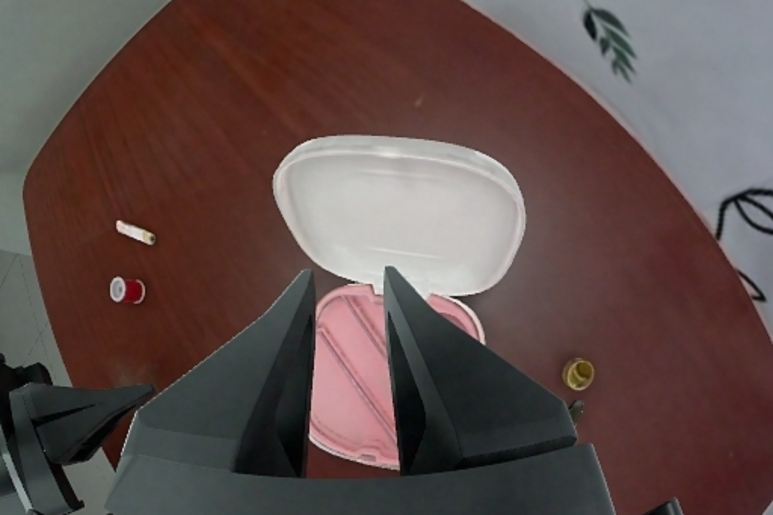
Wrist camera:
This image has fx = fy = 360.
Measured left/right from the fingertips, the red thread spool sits 21.2 centimetres to the left.
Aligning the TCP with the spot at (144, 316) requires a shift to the left.
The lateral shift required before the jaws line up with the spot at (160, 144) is 19.7 centimetres to the left.
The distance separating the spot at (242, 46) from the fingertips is 33.6 centimetres.
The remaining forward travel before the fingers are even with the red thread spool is 12.4 centimetres.
